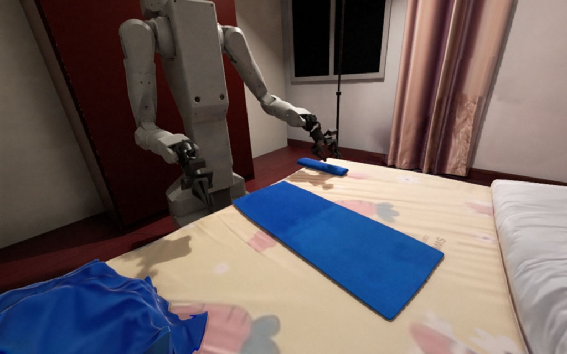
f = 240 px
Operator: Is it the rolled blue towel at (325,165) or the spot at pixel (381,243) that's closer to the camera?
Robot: The spot at pixel (381,243)
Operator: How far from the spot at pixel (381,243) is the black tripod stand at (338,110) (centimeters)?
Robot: 159.4 cm
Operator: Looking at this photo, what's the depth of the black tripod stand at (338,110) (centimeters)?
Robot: 206.7 cm
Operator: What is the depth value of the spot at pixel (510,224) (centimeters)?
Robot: 63.1 cm
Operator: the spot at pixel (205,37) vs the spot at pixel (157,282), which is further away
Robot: The spot at pixel (205,37)
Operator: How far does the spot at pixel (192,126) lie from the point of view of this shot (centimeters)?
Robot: 115.7 cm
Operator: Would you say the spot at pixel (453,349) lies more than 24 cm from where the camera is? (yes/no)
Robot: Yes
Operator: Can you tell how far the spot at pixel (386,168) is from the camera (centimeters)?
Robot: 120.4 cm
